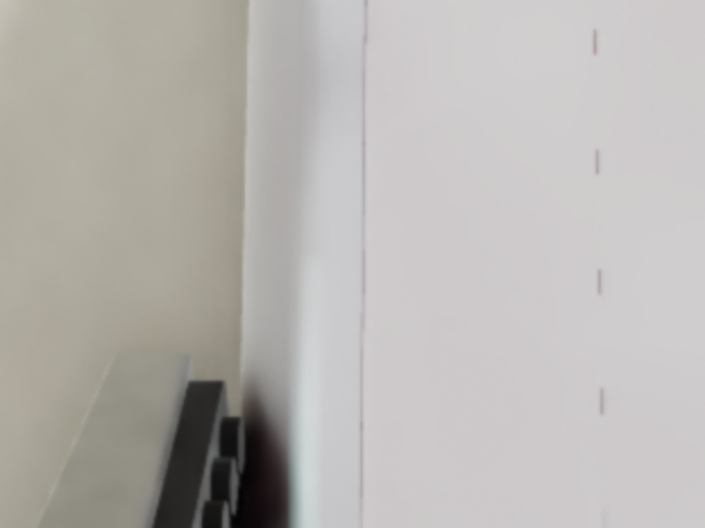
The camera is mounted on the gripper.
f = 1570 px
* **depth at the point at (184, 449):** 8.3cm
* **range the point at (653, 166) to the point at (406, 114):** 1.4cm
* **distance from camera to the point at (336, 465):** 8.3cm
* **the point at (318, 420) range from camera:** 8.4cm
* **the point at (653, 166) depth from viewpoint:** 8.6cm
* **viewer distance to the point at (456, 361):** 8.4cm
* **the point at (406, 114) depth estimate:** 8.7cm
